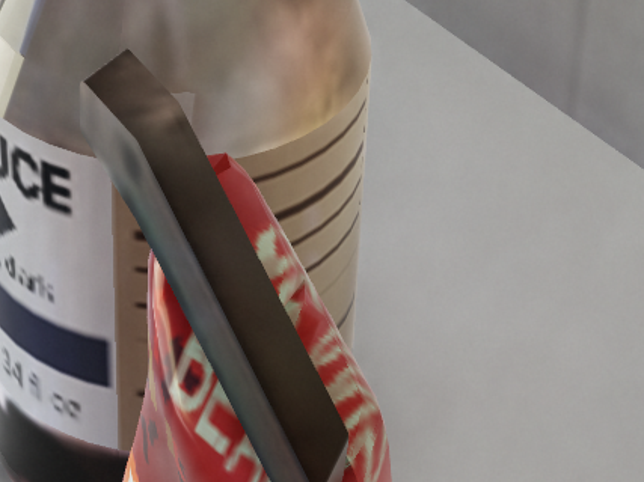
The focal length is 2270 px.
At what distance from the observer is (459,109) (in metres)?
0.662

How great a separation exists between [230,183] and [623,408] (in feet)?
0.656

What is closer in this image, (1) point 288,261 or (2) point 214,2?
(1) point 288,261

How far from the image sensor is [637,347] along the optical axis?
57.8 centimetres

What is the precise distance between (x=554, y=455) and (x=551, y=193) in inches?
4.21

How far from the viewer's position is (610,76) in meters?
0.642

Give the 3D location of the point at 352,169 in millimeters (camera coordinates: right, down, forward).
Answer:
(6, -15, 484)

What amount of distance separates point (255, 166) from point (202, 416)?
0.091 meters

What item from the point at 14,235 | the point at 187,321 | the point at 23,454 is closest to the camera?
the point at 187,321

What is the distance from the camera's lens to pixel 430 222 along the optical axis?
0.618m

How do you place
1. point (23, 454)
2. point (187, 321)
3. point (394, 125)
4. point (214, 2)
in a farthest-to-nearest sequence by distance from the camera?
point (394, 125)
point (23, 454)
point (214, 2)
point (187, 321)

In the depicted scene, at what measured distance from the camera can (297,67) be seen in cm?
45.4

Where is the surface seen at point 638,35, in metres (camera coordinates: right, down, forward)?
(0.087, -0.056, 0.625)

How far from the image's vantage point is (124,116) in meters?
0.369

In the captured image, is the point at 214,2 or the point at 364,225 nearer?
the point at 214,2

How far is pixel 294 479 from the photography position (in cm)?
35.4

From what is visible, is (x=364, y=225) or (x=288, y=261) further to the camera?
(x=364, y=225)

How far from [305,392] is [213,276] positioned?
23 millimetres

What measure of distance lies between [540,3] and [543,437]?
0.158 metres

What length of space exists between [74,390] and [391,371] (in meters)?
0.103

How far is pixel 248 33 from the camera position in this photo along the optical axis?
44.7 centimetres

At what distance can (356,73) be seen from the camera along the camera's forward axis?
0.472 meters

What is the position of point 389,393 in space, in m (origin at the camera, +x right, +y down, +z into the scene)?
(0.017, 0.038, 0.561)
